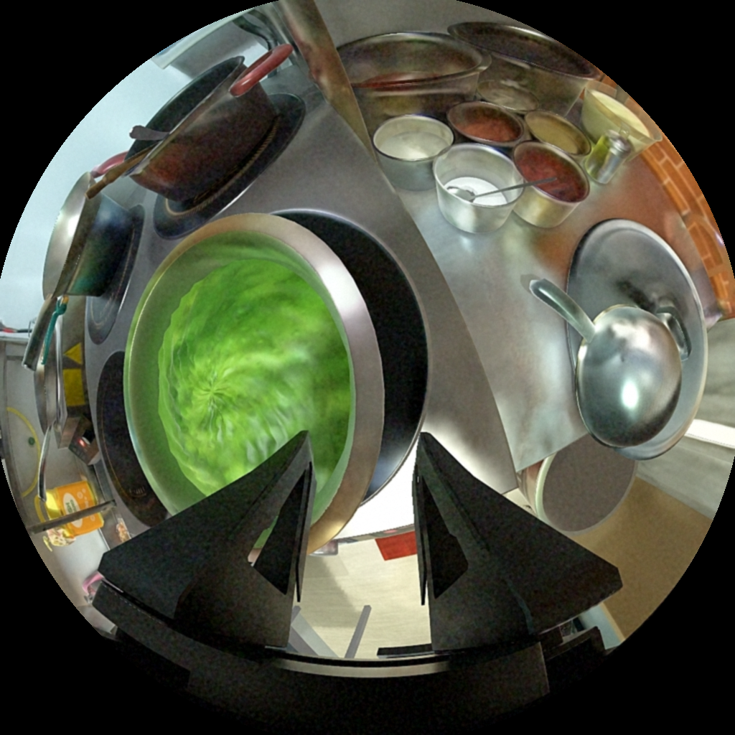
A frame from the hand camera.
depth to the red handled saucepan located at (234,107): 5.9 in
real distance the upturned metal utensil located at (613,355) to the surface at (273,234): 13.8 in
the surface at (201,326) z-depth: 5.7 in
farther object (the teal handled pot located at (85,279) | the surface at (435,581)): the teal handled pot located at (85,279)
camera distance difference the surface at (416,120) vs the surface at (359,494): 6.6 in
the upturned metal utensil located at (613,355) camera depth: 8.2 in
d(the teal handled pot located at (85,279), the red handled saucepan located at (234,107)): 14.7 in
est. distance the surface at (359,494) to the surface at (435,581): 1.9 in
